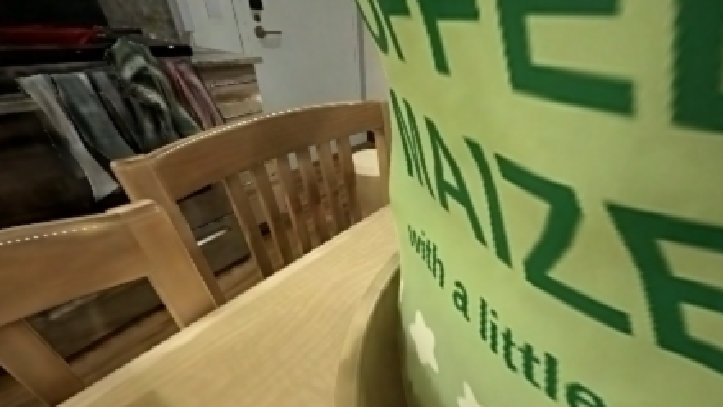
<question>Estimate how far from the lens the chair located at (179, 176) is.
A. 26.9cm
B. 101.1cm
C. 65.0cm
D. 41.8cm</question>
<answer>D</answer>
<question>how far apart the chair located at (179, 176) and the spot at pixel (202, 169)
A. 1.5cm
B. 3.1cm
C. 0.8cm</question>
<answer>B</answer>
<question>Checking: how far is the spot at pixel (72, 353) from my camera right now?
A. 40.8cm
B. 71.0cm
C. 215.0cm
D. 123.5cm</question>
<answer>D</answer>
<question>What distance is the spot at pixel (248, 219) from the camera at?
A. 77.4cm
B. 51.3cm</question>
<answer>B</answer>
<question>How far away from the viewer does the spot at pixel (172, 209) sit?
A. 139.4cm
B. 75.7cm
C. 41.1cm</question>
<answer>C</answer>
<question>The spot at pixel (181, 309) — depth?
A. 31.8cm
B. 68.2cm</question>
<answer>A</answer>
